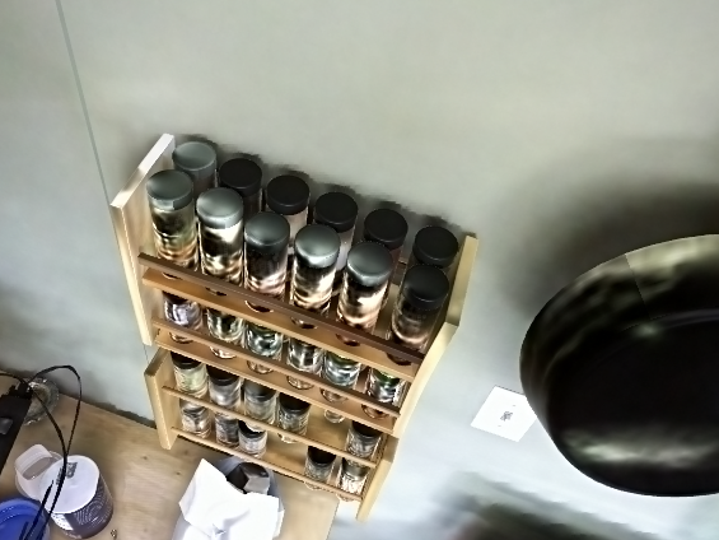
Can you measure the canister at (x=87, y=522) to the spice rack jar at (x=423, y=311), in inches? 29.5
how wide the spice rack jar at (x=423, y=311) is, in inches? 1.5
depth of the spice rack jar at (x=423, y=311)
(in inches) 21.1
